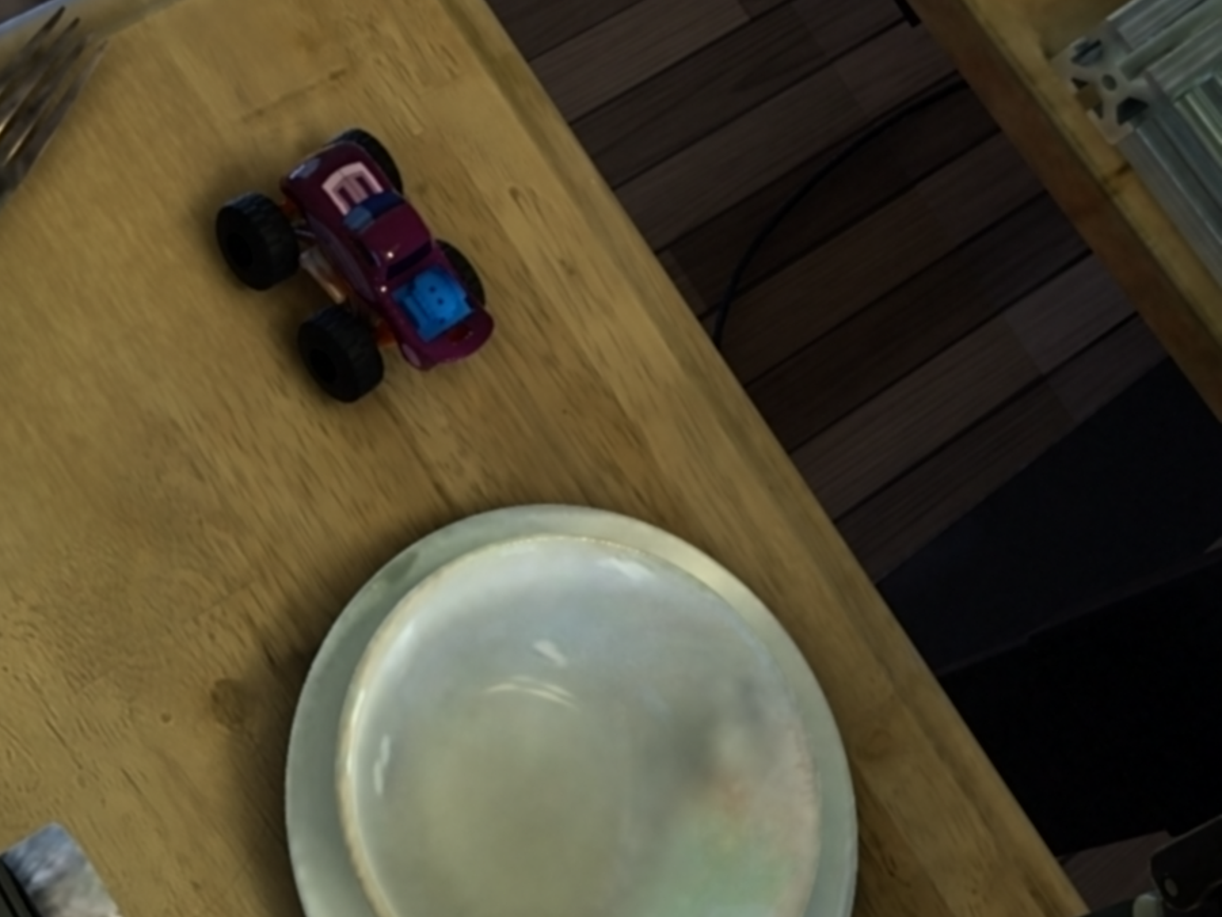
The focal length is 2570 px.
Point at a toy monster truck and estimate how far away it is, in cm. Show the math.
Pixel: (436, 304)
Opposite edges: (283, 175), (428, 371)
Size in the image = sqrt((428 - 283)**2 + (371 - 175)**2) = 244 px
True size ~ 6.9 cm
Depth = focal length * true size / size in the image = 2570 * 6.9 / 244 = 72.7 cm
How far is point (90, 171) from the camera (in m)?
0.744
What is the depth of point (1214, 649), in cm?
102.1
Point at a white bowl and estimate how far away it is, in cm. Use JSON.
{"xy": [609, 722], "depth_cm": 73.3}
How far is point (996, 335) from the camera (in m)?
1.952
